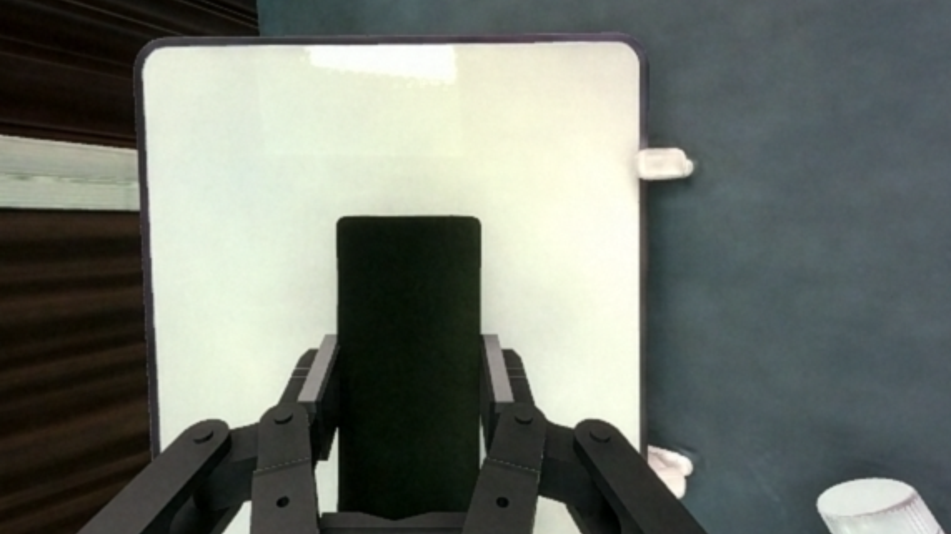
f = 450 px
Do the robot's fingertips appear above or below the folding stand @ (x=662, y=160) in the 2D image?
below
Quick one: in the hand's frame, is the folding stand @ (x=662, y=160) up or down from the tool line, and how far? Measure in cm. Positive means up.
5.9
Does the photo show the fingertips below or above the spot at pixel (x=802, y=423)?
above
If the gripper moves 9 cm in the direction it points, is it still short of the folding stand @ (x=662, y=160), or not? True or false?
false
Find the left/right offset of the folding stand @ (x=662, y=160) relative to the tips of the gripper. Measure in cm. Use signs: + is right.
10.6
